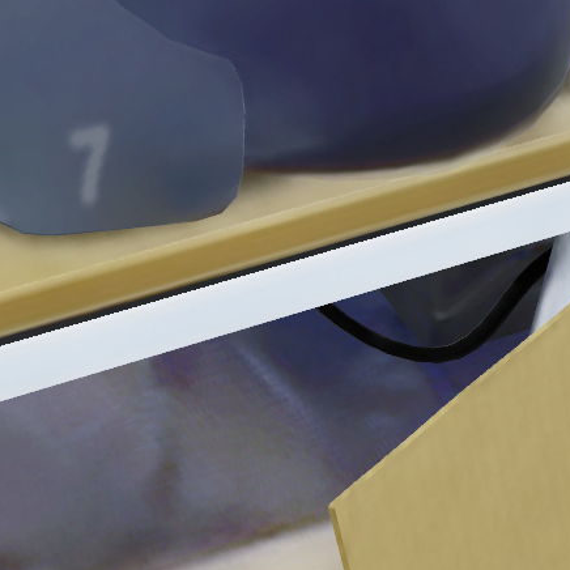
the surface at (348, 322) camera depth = 1.195m
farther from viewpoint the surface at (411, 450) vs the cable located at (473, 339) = the cable located at (473, 339)
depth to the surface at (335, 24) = 0.795m
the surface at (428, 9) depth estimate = 0.798m
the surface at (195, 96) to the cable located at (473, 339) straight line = 0.432m
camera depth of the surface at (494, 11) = 0.809m
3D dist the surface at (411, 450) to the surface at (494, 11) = 0.142m
